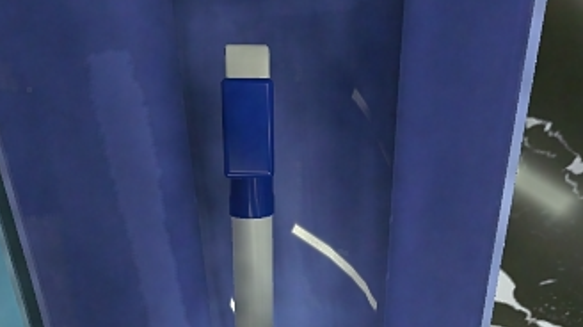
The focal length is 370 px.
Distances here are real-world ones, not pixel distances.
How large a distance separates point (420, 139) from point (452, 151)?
0.069ft

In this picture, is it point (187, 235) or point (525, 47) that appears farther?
point (187, 235)

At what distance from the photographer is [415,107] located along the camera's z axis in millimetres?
95

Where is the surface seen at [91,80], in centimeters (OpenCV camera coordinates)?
(-4.1, -1.6, 7.7)

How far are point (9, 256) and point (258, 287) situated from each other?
49 millimetres

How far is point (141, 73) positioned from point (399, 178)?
0.252 ft

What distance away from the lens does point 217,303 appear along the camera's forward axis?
0.138 m

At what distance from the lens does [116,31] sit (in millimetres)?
88

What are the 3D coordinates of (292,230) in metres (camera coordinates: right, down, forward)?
(0.000, 0.025, 0.128)

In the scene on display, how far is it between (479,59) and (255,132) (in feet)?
0.139

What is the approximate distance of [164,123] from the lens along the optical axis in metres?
0.110

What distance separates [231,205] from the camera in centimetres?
8.5

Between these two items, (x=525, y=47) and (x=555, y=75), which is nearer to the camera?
(x=525, y=47)

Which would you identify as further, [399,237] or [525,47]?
[399,237]

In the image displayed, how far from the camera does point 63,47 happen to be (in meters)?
0.070

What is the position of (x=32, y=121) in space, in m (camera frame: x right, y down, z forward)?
(-0.042, -0.006, 0.061)

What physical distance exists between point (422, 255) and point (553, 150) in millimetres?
64

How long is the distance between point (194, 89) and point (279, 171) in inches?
1.49

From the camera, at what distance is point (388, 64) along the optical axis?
0.116m

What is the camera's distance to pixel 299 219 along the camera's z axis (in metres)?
0.127

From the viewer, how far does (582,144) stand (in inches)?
4.53
